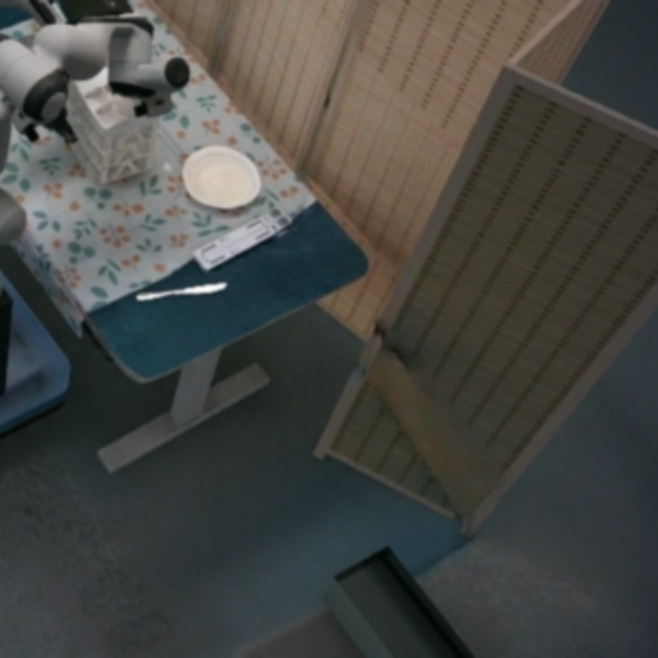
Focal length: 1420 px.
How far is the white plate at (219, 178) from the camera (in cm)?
375.6
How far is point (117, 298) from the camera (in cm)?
340.7
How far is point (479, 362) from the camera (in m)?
3.36
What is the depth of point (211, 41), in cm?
420.4
